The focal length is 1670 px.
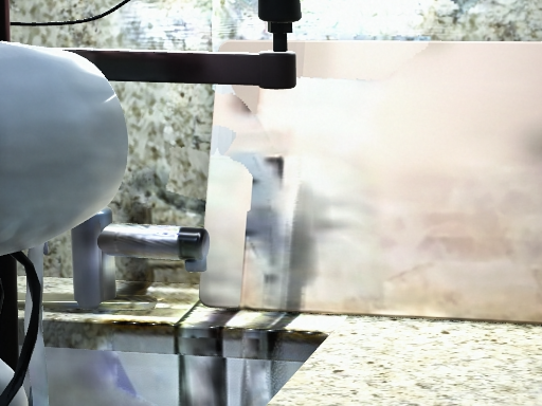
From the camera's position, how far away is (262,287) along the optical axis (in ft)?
5.90

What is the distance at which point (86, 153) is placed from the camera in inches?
32.91

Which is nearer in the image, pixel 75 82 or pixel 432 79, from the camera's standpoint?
pixel 75 82

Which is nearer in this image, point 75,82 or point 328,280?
point 75,82

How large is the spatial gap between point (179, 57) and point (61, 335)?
56.5 cm

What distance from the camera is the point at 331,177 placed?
5.897 feet

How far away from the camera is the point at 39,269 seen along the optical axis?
1.18 m

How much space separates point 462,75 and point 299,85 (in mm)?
179

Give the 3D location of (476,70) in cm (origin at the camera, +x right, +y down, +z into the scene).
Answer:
(21.9, -14.2, 177.5)

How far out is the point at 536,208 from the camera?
5.691 feet

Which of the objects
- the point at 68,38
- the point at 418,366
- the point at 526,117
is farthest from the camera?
the point at 68,38

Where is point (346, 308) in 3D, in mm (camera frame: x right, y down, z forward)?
(80, 112, 1770)

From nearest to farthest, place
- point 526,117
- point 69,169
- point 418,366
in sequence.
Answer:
point 69,169, point 418,366, point 526,117

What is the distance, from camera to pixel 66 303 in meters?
1.81

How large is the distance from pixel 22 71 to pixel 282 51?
49.7 cm

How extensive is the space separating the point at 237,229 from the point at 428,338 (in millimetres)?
261

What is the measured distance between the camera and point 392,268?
1.76m

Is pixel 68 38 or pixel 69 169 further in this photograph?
pixel 68 38

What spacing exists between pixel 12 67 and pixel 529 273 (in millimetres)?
997

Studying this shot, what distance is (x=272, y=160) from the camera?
5.964 ft

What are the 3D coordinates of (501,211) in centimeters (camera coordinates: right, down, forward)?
(24.1, 0.9, 174.4)

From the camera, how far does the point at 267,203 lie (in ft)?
5.94

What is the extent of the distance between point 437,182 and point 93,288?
15.20 inches
